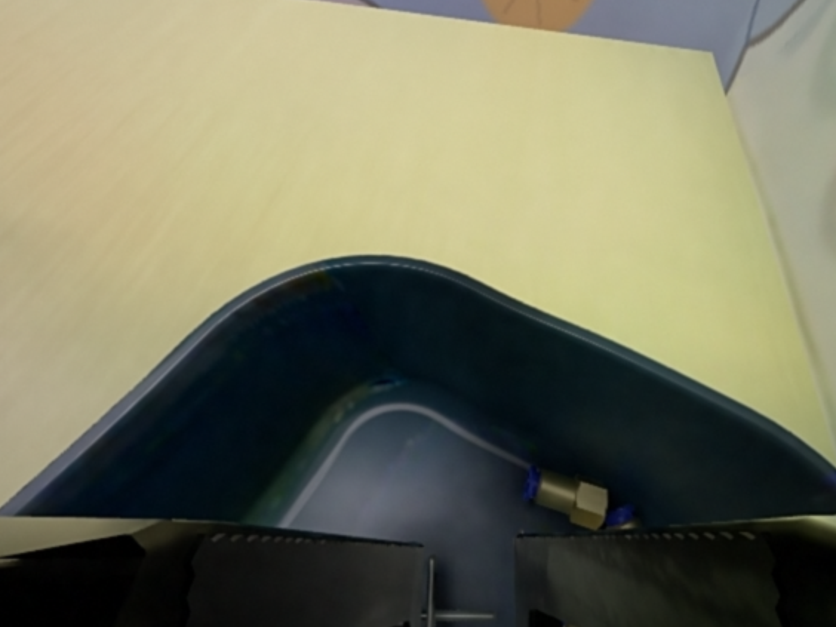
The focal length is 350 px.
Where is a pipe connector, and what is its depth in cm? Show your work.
Pixel: (593, 501)
Endpoints: (526, 481), (606, 508)
Span in pixels = sqrt((606 - 526)**2 + (508 - 481)**2) = 84 px
Physical span ~ 2.7 cm
Distance = focal length * physical span / span in pixels = 350 * 2.7 / 84 = 11.3 cm
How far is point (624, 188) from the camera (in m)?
0.217
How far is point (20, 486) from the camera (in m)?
0.127
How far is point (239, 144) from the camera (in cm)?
21.6
